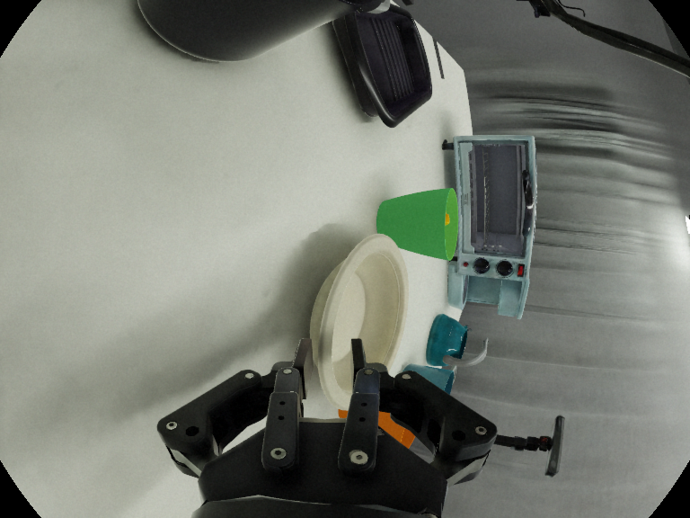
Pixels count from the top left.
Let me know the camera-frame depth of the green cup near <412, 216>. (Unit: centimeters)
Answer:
26.7
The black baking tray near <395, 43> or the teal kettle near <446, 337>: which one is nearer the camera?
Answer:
black baking tray
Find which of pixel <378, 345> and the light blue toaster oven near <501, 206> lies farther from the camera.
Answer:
light blue toaster oven near <501, 206>
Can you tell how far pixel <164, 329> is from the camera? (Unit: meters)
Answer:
0.118
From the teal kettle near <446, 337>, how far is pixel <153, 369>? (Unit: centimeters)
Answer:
54.2
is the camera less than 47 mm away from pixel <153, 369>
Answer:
no
